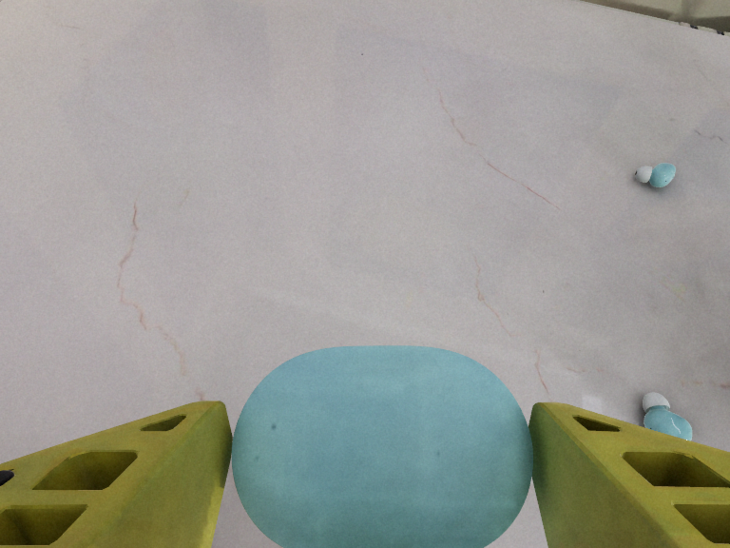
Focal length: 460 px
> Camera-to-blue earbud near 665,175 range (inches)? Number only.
13.2
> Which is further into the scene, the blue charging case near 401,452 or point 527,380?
point 527,380
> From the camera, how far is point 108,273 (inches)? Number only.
10.2
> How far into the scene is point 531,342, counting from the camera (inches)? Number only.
10.4
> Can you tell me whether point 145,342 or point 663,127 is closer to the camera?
point 145,342
